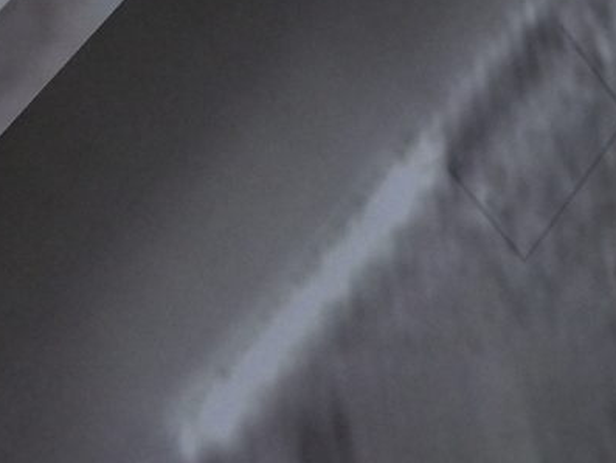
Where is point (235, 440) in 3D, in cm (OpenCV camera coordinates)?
(-1.0, 2.8, 18.6)

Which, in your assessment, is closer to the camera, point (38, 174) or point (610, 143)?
point (38, 174)

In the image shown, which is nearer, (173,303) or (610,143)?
(173,303)

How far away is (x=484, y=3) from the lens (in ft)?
0.646

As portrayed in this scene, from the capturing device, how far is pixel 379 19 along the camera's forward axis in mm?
190

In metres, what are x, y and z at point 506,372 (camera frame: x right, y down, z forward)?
(0.029, 0.020, 0.204)

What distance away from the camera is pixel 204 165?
18.1cm

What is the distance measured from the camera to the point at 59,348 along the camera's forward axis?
17.4cm

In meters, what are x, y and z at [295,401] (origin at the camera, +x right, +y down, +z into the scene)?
(-0.002, 0.023, 0.189)

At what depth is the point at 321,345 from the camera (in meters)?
0.190

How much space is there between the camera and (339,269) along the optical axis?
0.191 m

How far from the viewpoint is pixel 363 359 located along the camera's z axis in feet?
0.635

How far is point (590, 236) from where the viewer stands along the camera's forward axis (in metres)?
0.208

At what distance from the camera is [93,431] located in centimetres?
17.7

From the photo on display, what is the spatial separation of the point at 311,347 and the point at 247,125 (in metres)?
0.031

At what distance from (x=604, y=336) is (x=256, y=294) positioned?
0.057 meters

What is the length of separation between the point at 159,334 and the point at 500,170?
0.181 feet
